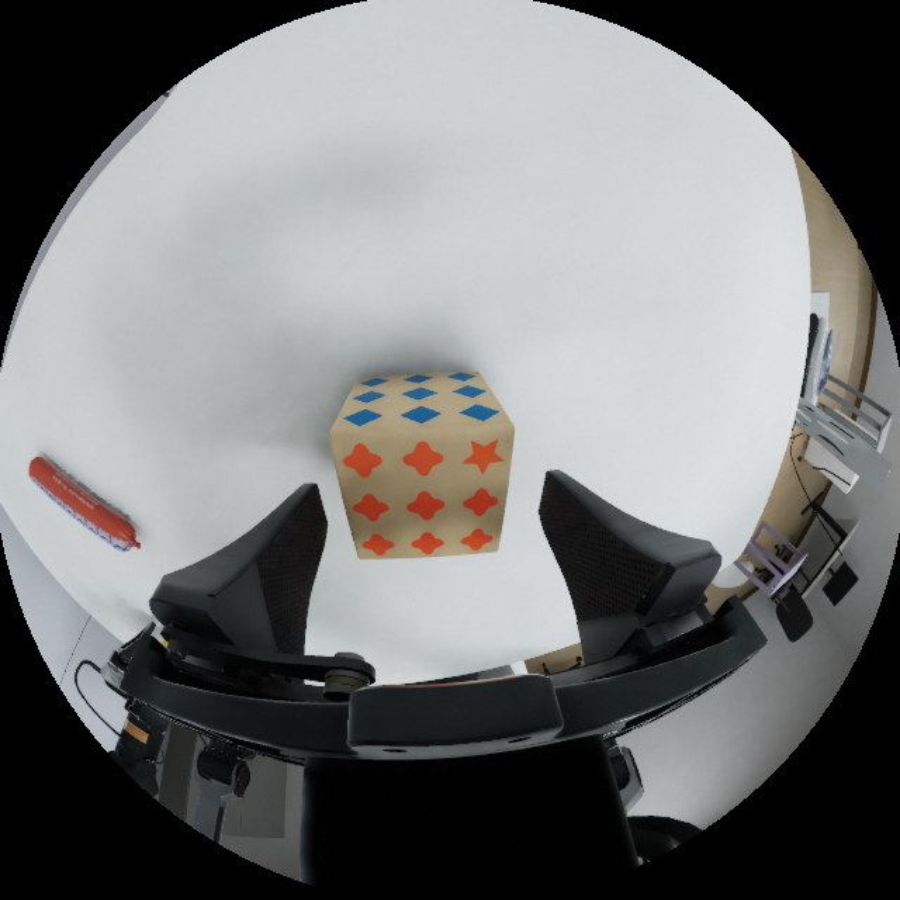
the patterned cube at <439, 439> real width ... 5.5 cm.
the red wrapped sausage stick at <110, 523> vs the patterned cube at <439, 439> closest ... The patterned cube.
